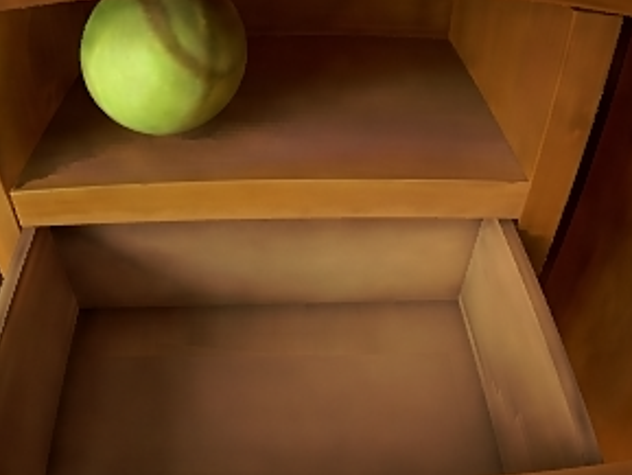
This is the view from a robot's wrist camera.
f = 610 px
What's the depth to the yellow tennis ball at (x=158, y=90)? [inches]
Approximately 7.7 inches.
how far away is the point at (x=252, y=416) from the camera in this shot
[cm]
Approximately 23.0 centimeters.
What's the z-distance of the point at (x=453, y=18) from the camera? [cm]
Approximately 30.5 centimeters.
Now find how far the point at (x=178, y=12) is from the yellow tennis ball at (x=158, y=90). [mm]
Approximately 28 millimeters.
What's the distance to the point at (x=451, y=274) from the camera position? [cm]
Approximately 26.7 centimeters.
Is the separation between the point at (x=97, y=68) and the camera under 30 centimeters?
Yes.
